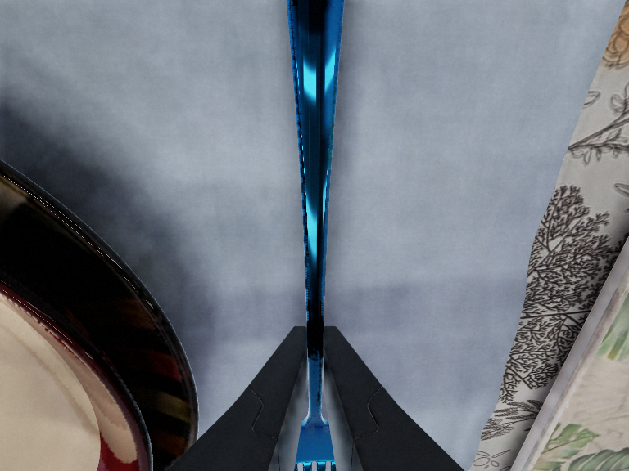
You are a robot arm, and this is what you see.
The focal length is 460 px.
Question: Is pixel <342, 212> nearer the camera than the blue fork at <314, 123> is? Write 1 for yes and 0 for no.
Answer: 0

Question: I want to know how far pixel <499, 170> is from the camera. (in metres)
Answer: 0.141 m

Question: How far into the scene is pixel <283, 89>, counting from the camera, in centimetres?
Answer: 12.1 cm

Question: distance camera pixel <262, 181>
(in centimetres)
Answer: 13.4 cm

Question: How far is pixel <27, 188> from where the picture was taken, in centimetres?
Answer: 9.8 cm

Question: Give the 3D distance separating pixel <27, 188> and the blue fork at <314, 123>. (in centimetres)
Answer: 6.3 cm

